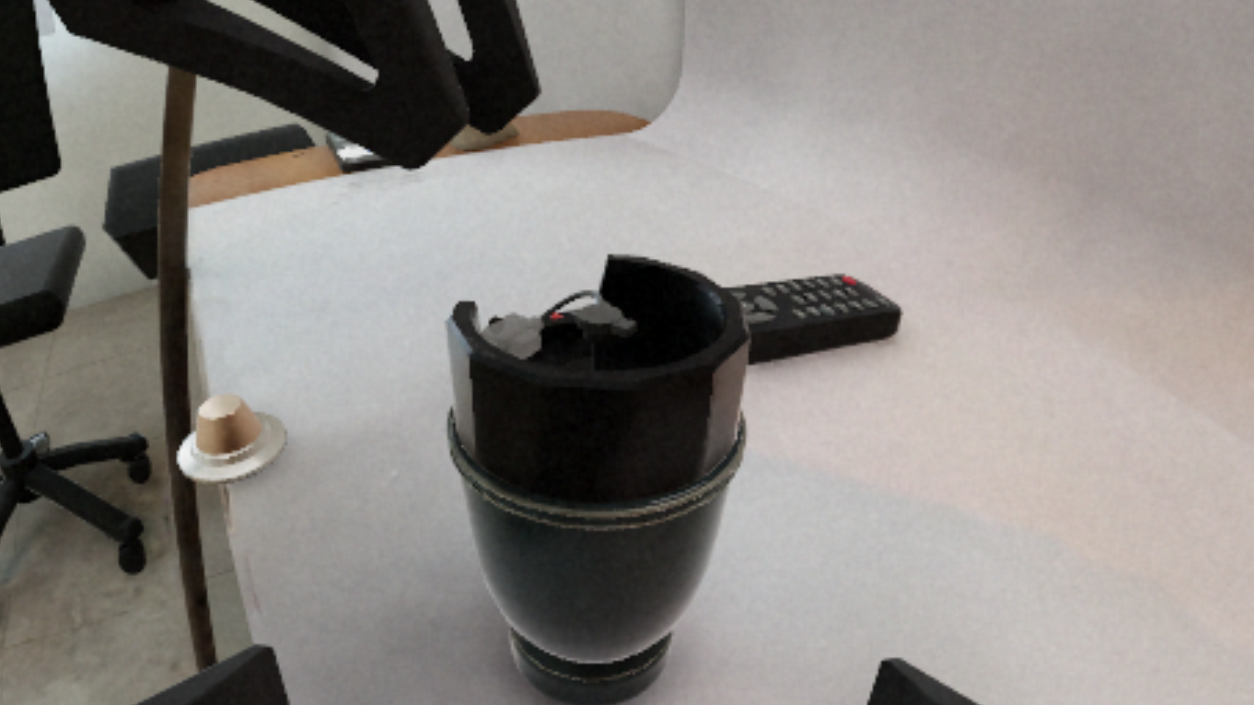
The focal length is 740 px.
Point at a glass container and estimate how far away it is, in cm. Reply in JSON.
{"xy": [570, 496], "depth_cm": 13.0}
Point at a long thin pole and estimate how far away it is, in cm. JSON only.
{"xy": [175, 250], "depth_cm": 42.0}
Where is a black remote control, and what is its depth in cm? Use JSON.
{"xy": [783, 319], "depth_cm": 32.5}
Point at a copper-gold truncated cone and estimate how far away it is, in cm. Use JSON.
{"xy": [236, 435], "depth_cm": 25.7}
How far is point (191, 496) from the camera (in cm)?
50.0
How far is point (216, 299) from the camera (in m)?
0.390
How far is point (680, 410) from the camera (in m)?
0.124
